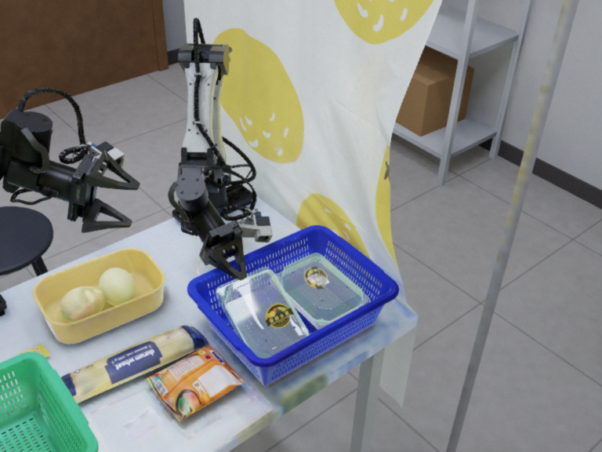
Q: depth of the pale yellow-green fruit at (x=116, y=289)
(1) 0.31 meters (2) 0.85 meters (3) 1.39 meters (4) 0.51 meters
A: (3)
Q: Going by depth from the camera, is the spaghetti pack at (x=125, y=366) the nearer one relative to the point at (x=274, y=223)?
(1) Yes (2) No
A: (1)
Q: Is the blue basket at (x=323, y=235) further away from the camera than the orange food packet at (x=198, y=388)?
(1) Yes (2) No
A: (1)
Q: Please report the distance between the lens and the green basket at (x=36, y=385).
(1) 2.66 meters (2) 0.81 meters (3) 1.79 meters (4) 1.20 meters
A: (4)
Q: Can you estimate how far the pale yellow-green fruit at (x=116, y=289) is from the green basket at (x=36, y=385)?
(1) 0.73 meters (2) 1.24 meters (3) 0.25 meters (4) 0.43 meters
A: (3)
Q: If I'm looking through this camera, how far away is the point at (x=452, y=122)?
(1) 2.95 meters (2) 0.94 meters (3) 1.38 meters (4) 2.02 meters
A: (1)
Q: Can you tell how far the point at (x=0, y=399) is from the camera?
(1) 2.32 meters (2) 1.18 meters
A: (2)
Q: Can you estimate how far the point at (x=452, y=122) is from the point at (x=0, y=399)?
(1) 2.23 meters (2) 3.39 meters
A: (1)
